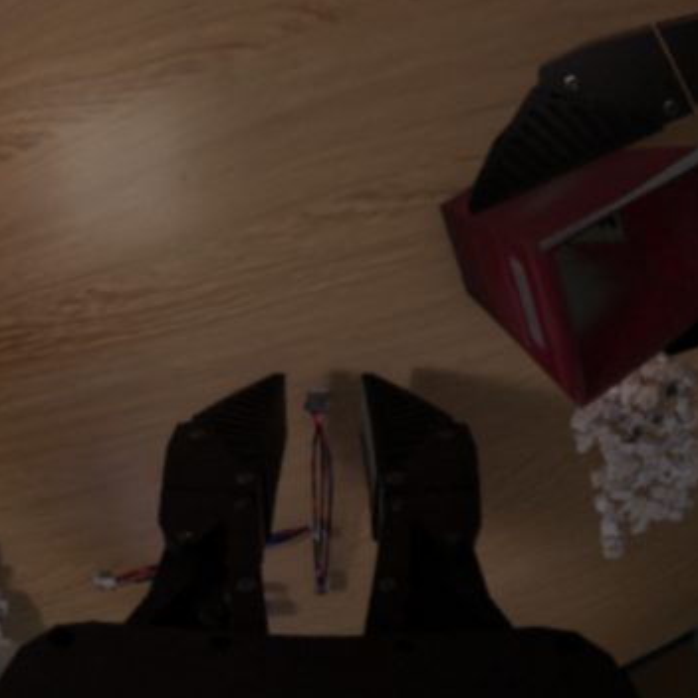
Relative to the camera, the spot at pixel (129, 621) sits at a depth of 8.5 centimetres.
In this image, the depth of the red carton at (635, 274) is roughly 14.1 centimetres.
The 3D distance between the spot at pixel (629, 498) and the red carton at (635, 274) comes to 15.8 centimetres.
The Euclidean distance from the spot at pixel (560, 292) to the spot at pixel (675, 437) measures 19.7 centimetres.
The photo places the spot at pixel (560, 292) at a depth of 10.5 centimetres.
